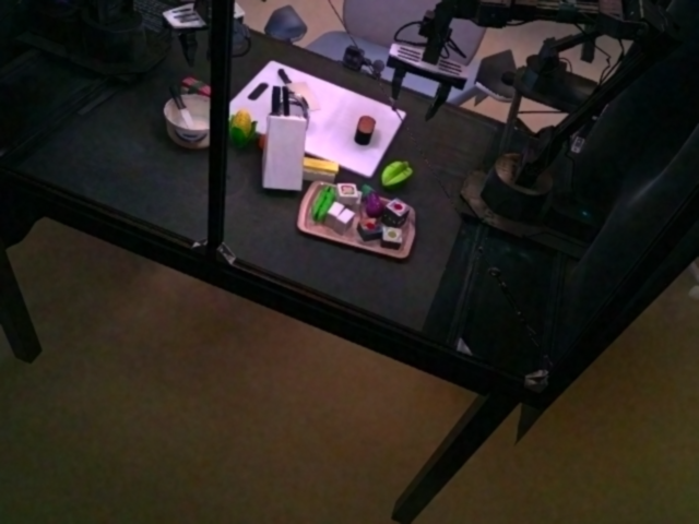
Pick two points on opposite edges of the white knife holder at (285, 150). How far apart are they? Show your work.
True span: about 7.9 cm
Edges: (263, 151), (304, 154)
Span in the image = sqrt((304 - 263)^2 + (154 - 151)^2) = 41 px
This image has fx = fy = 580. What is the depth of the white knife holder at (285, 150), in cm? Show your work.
Distance = focal length * true span / span in the image = 580 * 7.9 / 41 = 111.8 cm
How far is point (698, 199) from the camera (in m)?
0.64
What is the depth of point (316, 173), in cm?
117.6
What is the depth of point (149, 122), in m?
1.21
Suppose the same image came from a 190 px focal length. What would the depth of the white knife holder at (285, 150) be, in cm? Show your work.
Distance = focal length * true span / span in the image = 190 * 7.9 / 41 = 36.6 cm
